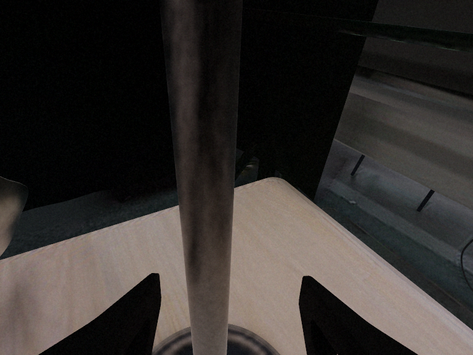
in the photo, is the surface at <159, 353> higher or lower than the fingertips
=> The surface at <159, 353> is lower in the photo.
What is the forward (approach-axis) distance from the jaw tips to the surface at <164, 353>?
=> About 7.9 centimetres along the axis.
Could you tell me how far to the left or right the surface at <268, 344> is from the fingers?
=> 3.3 centimetres right.
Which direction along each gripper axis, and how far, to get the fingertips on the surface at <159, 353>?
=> That's 6.2 centimetres left, 14.8 centimetres down and 8.0 centimetres forward.
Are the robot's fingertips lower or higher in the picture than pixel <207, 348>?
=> The robot's fingertips are higher in the picture.
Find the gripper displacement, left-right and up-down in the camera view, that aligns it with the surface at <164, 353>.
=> Just 5.7 centimetres left and 14.7 centimetres down.
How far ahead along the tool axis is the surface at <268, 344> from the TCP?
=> About 9.0 centimetres.
